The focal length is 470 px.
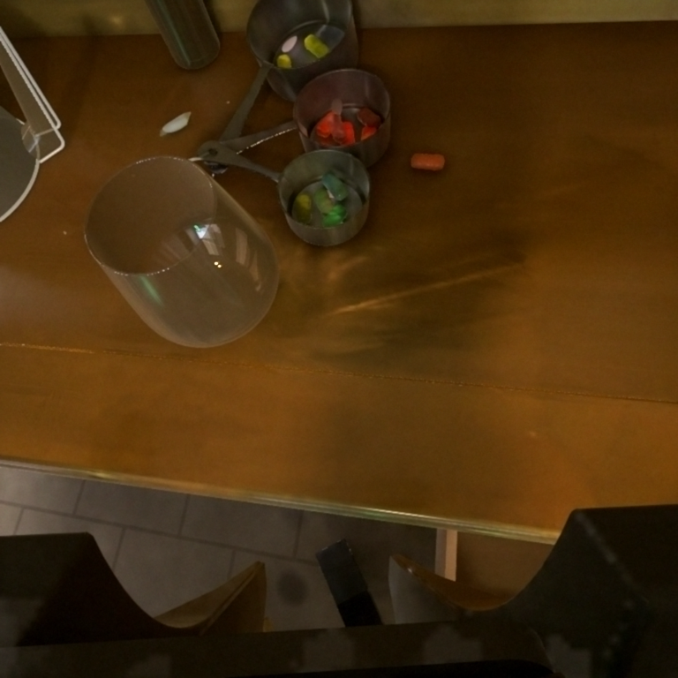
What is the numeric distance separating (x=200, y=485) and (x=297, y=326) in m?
0.121

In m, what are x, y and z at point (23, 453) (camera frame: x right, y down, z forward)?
(-0.215, 0.078, 0.316)

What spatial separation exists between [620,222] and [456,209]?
0.354ft

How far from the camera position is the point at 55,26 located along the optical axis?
43.5 cm

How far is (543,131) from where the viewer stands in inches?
13.56

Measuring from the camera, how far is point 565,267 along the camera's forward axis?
0.309m

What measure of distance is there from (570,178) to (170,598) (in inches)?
46.80

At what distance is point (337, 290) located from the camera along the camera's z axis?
0.325 m

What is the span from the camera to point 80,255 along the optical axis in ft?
1.188

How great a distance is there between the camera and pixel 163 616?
8.7 centimetres

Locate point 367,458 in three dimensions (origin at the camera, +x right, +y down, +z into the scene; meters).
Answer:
(0.018, 0.074, 0.287)

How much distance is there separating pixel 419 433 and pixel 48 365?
0.873ft

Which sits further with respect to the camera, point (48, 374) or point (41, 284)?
point (41, 284)

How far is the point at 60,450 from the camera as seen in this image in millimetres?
314

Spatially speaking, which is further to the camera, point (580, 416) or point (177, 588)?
point (177, 588)

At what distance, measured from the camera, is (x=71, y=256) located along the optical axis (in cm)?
36.3

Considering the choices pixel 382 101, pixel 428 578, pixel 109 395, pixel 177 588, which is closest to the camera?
pixel 428 578
